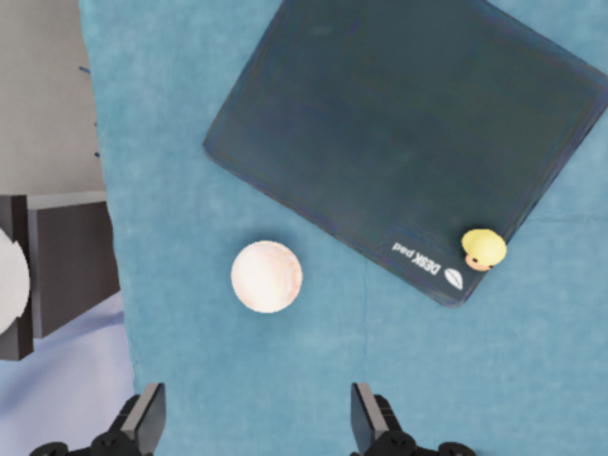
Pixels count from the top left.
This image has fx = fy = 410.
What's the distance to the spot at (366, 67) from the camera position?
roughly 38.0 centimetres
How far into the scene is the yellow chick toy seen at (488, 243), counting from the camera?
roughly 36.7 centimetres
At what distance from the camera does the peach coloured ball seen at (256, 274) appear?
roughly 34.9 centimetres
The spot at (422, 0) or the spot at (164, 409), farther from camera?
the spot at (422, 0)
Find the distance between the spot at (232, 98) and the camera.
roughly 38.4 centimetres
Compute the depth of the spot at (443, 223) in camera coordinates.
roughly 39.8 centimetres
